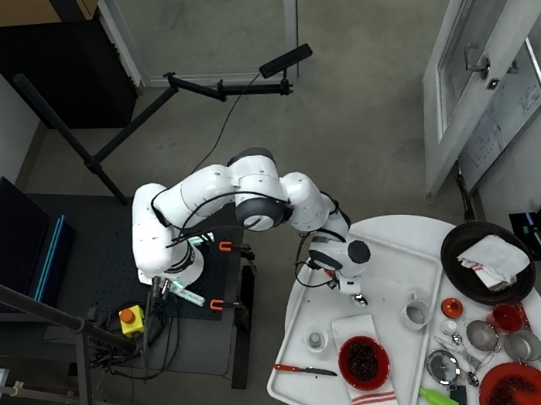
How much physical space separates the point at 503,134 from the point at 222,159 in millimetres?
1595

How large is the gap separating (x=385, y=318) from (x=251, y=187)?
0.84m

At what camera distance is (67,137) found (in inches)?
47.25

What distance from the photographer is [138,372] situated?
2193 mm

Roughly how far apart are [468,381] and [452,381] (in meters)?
0.07

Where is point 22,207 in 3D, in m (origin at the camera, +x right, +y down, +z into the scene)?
(-0.785, 0.014, 1.300)

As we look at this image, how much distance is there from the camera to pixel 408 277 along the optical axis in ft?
5.18

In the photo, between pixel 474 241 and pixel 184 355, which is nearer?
pixel 184 355

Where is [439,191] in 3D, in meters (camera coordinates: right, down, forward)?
(0.997, -0.072, 2.527)

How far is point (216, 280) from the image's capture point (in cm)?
143.8

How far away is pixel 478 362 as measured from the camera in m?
1.44

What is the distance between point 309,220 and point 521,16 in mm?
1016

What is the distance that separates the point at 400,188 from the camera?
2.55 m

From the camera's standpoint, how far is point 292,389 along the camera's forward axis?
4.726ft

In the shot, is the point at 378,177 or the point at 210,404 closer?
the point at 210,404

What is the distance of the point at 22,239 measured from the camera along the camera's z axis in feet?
4.28

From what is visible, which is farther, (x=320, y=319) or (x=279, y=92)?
(x=320, y=319)
